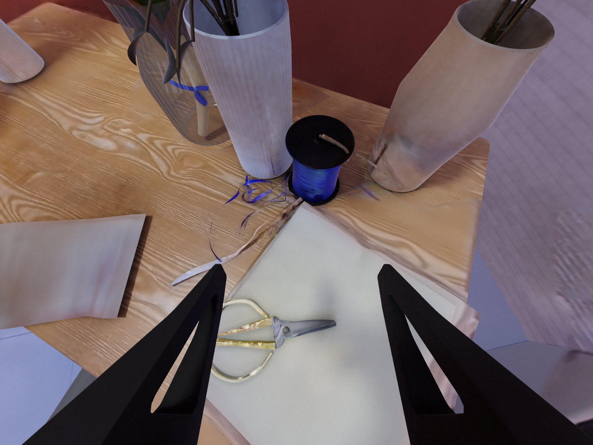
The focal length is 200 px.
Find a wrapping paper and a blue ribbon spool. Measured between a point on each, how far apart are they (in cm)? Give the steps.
Wrapping paper: at (92, 249), depth ≈ 29.7 cm
Blue ribbon spool: at (320, 174), depth ≈ 26.4 cm
Difference across the image ≈ 35.0 cm
Depth difference = 29.7 − 26.4 = 3.3 cm
Distance = √(difference across the image² + depth difference²) = √(35.0² + 3.3²) = 35.2 cm
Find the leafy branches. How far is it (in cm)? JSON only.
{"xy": [180, 53], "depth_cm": 13.1}
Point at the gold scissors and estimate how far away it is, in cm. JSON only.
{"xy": [289, 329], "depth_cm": 25.5}
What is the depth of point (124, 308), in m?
0.274
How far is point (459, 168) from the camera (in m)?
0.357
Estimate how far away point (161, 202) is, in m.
0.333
